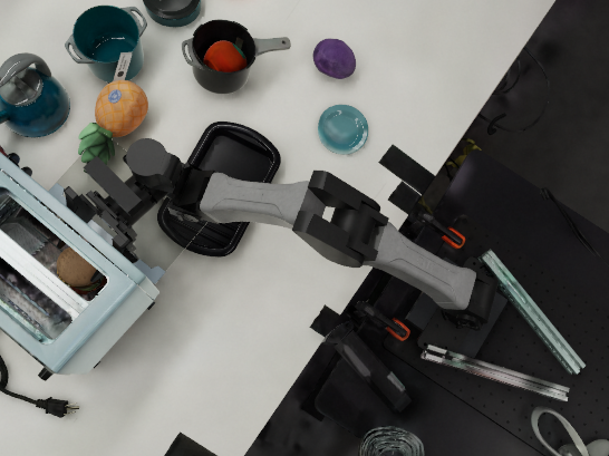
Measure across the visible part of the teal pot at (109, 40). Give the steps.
Physical span ≈ 12.8 cm
Opposite edges: (65, 41), (141, 45)
Span in the image = √((141 − 65)² + (45 − 41)²) = 76 px
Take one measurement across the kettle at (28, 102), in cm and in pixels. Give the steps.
Physical span ≈ 14.4 cm
Opposite edges: (19, 134), (41, 57)
Span in the image = √((41 − 19)² + (134 − 57)²) = 80 px
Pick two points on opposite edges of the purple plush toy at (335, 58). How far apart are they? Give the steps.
Physical span ≈ 8.8 cm
Opposite edges: (314, 48), (355, 68)
Span in the image = √((355 − 314)² + (68 − 48)²) = 46 px
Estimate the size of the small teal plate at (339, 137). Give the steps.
Physical span ≈ 9.9 cm
Opposite edges: (317, 129), (368, 129)
Span in the image = 368 − 317 = 51 px
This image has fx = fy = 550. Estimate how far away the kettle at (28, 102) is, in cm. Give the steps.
Depth = focal length × physical span ÷ span in the image = 550 × 14.4 ÷ 80 = 99.0 cm
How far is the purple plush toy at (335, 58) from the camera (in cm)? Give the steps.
Depth = focal length × physical span ÷ span in the image = 550 × 8.8 ÷ 46 = 105.2 cm
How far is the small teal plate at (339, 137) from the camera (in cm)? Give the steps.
Depth = focal length × physical span ÷ span in the image = 550 × 9.9 ÷ 51 = 106.8 cm
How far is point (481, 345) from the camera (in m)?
1.002
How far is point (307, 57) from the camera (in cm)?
110.9
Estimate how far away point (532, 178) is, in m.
1.969
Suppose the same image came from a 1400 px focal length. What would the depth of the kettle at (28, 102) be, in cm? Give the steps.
Depth = focal length × physical span ÷ span in the image = 1400 × 14.4 ÷ 80 = 252.0 cm
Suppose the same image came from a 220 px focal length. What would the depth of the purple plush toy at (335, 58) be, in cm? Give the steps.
Depth = focal length × physical span ÷ span in the image = 220 × 8.8 ÷ 46 = 42.1 cm
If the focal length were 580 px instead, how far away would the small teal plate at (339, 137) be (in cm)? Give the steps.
Depth = focal length × physical span ÷ span in the image = 580 × 9.9 ÷ 51 = 112.6 cm
